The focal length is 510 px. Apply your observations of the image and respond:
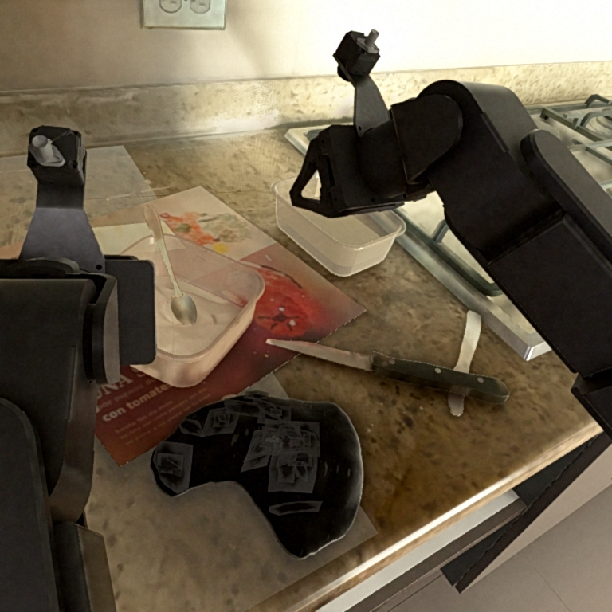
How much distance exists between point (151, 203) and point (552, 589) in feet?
4.383

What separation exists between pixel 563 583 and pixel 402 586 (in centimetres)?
81.2

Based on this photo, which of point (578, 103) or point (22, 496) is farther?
point (578, 103)

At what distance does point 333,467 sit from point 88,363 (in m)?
0.204

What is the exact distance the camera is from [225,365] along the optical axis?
0.461m

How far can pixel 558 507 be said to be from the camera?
3.130 feet

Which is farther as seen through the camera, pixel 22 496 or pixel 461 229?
pixel 461 229

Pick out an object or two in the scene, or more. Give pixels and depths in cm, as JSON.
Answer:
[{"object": "cabinet door", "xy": [590, 481], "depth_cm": 95.2}, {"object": "metal spoon", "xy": [181, 312], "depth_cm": 49.0}, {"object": "black-handled knife", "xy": [492, 394], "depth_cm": 46.5}, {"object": "hob pan grate", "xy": [453, 260], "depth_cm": 60.4}, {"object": "silvery flat utensil", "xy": [465, 348], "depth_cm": 52.4}]

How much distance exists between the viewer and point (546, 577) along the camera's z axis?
1.303 metres

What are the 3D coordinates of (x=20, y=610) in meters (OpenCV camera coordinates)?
(-0.084, 0.090, 0.151)

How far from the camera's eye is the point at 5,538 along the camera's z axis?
0.520ft

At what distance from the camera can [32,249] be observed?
29.2 centimetres

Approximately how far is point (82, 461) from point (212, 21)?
656mm

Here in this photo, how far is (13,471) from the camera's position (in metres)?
0.167

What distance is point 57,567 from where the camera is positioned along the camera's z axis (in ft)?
0.539

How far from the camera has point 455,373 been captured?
47.7 cm

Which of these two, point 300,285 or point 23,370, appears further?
point 300,285

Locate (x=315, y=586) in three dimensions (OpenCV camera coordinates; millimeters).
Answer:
(7, 186, 338)
